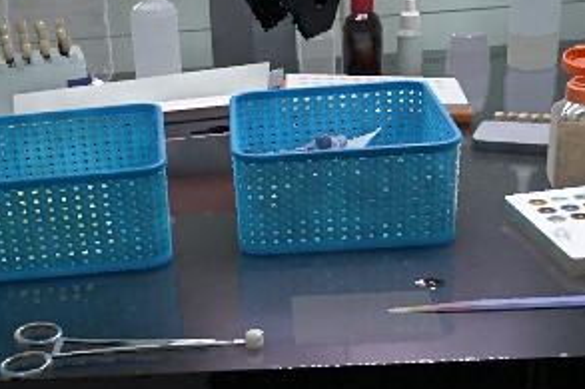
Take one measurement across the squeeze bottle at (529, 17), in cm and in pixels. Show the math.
Real size ≈ 4.0 cm
Edges: (509, 16), (558, 20)
Size in pixels = √((558 - 509)² + (20 - 16)²) = 49 px
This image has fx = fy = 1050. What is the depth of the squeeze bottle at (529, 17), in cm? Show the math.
Depth = focal length × real size / size in pixels = 1050 × 4.0 / 49 = 85.7 cm
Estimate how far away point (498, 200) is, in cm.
65.3
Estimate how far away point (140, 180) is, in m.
0.58
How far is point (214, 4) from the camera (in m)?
0.91
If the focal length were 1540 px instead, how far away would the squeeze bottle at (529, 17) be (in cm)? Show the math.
Depth = focal length × real size / size in pixels = 1540 × 4.0 / 49 = 125.7 cm
